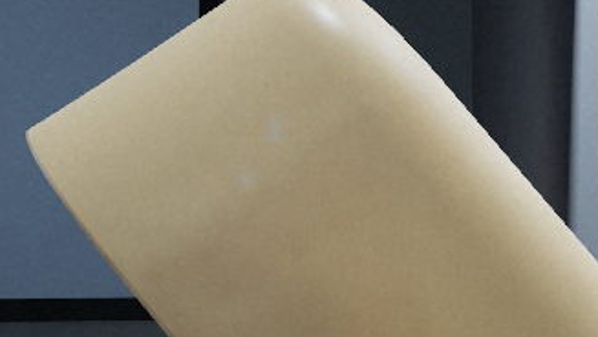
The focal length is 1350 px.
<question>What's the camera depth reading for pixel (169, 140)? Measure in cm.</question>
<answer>28.5 centimetres</answer>
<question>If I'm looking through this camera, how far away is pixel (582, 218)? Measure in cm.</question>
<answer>208.6 centimetres</answer>
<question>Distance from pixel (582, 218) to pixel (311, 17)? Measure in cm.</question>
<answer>185.2 centimetres</answer>
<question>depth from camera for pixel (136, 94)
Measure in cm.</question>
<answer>29.8 centimetres</answer>
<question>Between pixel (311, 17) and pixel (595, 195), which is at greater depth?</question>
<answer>pixel (595, 195)</answer>
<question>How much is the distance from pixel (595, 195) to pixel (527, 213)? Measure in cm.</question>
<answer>175.8 centimetres</answer>
